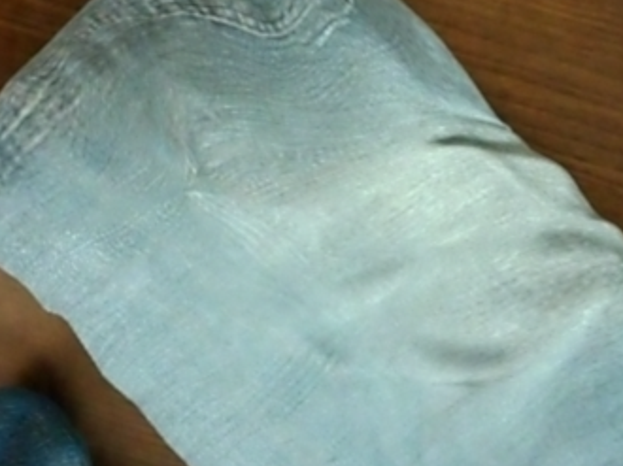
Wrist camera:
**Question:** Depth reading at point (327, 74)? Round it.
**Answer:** ~16 centimetres.

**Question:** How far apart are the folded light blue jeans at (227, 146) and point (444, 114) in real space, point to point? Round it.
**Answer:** ~6 centimetres.

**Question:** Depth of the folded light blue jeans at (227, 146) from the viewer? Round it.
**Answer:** ~17 centimetres.

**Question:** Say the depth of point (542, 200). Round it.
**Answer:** ~18 centimetres.

